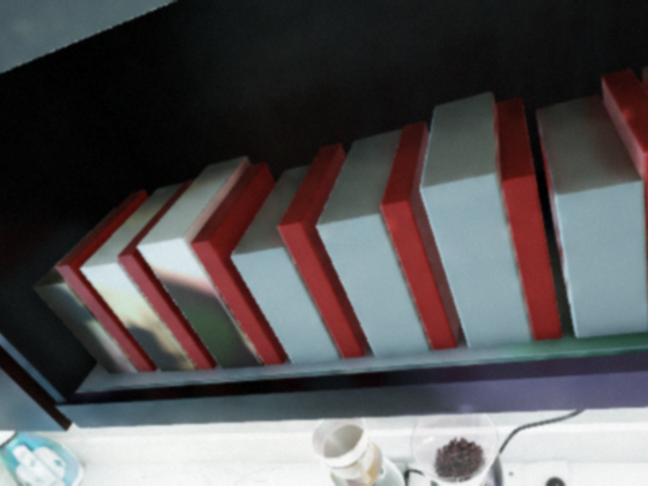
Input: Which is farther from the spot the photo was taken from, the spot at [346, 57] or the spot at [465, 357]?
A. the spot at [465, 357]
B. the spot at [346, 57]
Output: B.
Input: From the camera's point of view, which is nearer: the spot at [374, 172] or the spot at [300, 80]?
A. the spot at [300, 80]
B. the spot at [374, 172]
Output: B.
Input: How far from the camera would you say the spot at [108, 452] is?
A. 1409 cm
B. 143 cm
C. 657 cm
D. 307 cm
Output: B.
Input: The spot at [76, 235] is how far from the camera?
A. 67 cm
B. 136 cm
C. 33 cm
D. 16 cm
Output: A.
